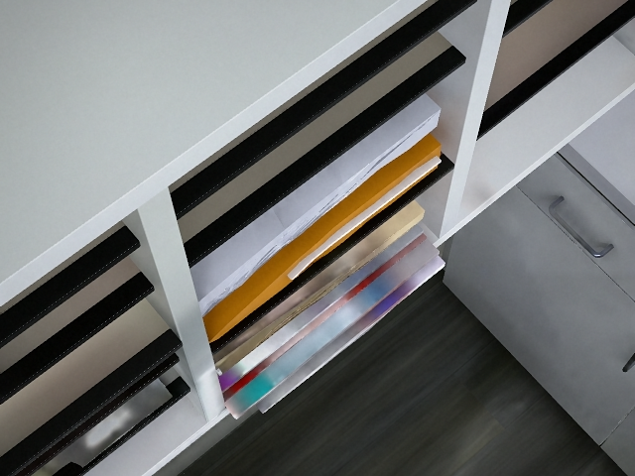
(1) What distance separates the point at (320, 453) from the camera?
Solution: Depth: 8 ft.
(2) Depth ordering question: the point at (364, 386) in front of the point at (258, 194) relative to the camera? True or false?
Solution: False.
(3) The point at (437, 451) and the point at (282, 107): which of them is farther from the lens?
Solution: The point at (437, 451), it's more distant.
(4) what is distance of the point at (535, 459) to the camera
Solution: The depth is 8 ft.
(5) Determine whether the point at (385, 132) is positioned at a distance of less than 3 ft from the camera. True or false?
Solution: True.
